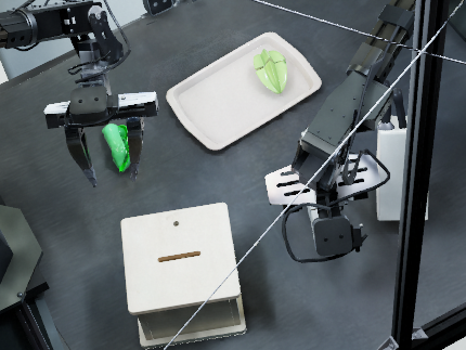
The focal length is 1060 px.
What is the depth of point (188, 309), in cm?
143.1
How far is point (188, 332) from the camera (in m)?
1.489
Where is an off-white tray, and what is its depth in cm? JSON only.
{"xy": [231, 109], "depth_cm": 168.6}
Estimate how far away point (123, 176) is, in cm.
165.0
